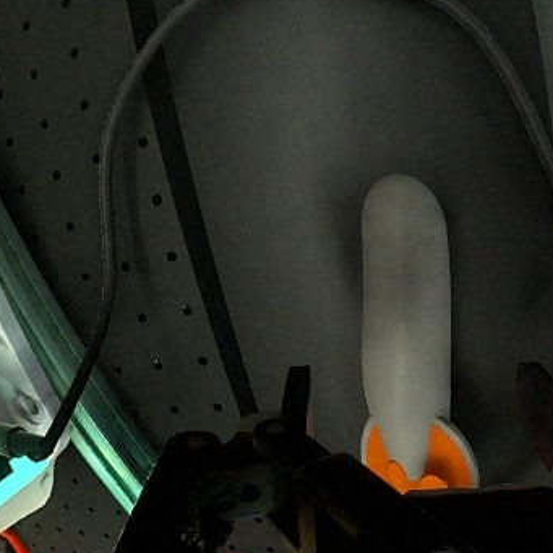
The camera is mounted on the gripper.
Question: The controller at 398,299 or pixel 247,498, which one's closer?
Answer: pixel 247,498

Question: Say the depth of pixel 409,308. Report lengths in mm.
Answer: 162 millimetres

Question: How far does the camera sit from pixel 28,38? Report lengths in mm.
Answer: 200 millimetres

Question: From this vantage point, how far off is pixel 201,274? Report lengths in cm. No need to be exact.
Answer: 22 centimetres

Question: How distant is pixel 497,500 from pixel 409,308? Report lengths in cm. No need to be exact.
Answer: 8 centimetres

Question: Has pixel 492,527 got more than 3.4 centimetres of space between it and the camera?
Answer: yes

